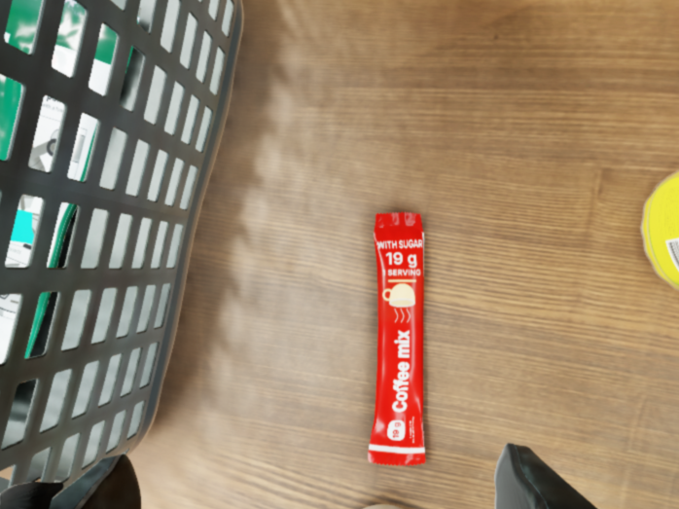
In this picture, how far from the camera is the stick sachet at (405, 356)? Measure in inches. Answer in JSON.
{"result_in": 13.7}
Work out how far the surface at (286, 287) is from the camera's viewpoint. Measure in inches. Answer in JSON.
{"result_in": 14.8}
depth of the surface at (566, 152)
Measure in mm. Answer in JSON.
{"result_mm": 344}
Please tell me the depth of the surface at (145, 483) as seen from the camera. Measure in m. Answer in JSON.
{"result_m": 0.391}
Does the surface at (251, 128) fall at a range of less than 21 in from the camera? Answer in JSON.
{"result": true}
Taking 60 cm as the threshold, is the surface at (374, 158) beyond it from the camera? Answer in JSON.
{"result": false}
